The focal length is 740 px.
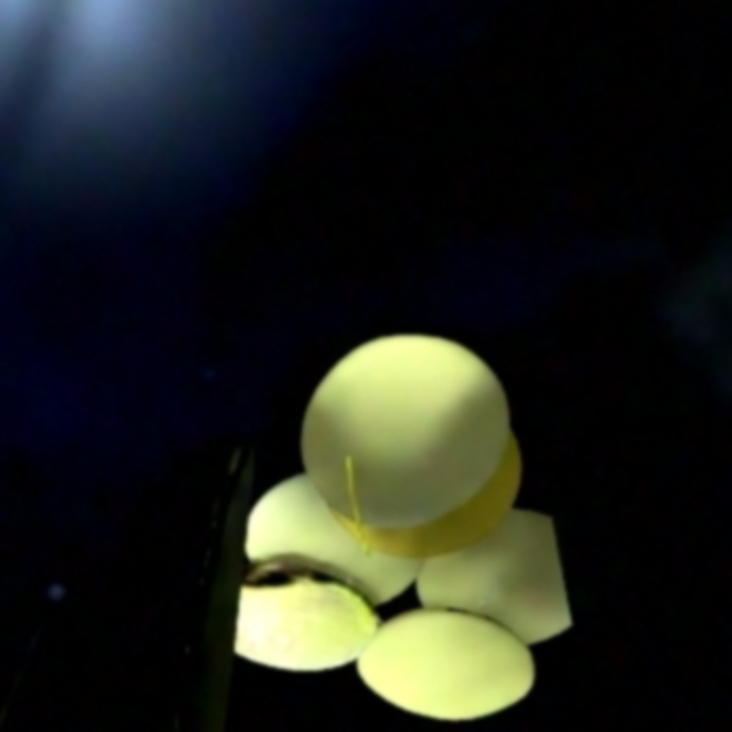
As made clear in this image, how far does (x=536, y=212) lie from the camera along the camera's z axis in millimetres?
109

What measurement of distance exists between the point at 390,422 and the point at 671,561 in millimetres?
53

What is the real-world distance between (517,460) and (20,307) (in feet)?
0.277

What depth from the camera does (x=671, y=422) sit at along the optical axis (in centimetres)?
12.5

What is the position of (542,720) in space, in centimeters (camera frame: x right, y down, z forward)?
(3.7, 7.6, 16.0)

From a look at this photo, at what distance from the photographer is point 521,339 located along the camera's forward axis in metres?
0.118

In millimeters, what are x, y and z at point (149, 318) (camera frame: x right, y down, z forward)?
(-35, -8, 117)

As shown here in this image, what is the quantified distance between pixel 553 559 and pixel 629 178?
6.7cm

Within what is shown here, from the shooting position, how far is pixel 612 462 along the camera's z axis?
9.5 centimetres

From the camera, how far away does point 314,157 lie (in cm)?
10.5

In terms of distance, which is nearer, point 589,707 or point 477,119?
point 477,119

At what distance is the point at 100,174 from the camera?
10.7 centimetres

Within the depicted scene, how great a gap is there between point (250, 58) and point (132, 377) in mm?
54

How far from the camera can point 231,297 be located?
115 mm

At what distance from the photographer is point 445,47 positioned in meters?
0.099

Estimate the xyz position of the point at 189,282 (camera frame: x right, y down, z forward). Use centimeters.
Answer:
(-2.7, -1.3, 11.4)

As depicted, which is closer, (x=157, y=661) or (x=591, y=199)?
(x=157, y=661)

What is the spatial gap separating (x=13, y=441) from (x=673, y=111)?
0.117 metres

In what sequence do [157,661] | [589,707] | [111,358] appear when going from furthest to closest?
[589,707] > [111,358] > [157,661]

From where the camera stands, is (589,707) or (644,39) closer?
(644,39)

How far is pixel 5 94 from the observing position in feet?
0.333

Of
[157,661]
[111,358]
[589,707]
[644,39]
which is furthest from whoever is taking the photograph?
[589,707]

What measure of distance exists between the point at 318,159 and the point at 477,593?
83mm
